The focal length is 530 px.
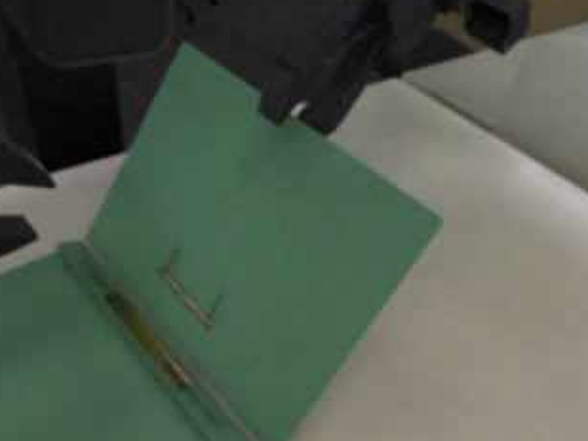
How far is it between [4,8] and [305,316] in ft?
1.783

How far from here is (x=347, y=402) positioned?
0.522 metres

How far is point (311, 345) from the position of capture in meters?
0.456

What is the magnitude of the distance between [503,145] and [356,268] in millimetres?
636

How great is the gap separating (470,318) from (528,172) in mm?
385

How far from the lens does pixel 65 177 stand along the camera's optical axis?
0.732 m

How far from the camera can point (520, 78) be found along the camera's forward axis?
0.909m

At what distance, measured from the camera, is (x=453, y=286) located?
66.7cm

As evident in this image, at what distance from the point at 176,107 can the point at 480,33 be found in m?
0.314

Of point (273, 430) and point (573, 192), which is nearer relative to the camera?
point (273, 430)

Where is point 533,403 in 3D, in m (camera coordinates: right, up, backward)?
(0.255, -0.196, -0.547)

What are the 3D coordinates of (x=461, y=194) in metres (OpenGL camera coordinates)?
(0.262, 0.037, -0.823)

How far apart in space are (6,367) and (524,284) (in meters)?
0.607

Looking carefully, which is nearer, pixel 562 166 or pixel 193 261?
pixel 193 261

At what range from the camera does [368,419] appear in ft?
1.673

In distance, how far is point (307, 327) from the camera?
461mm

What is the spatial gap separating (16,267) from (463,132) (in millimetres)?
758

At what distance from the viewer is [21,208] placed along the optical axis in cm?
67.6

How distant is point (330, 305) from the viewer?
45.1cm

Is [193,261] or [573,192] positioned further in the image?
[573,192]

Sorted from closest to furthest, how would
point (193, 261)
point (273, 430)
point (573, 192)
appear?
point (273, 430) < point (193, 261) < point (573, 192)

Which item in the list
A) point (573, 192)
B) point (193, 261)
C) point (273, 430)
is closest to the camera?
point (273, 430)

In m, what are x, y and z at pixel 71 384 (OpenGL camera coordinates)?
(-0.210, -0.157, -0.499)
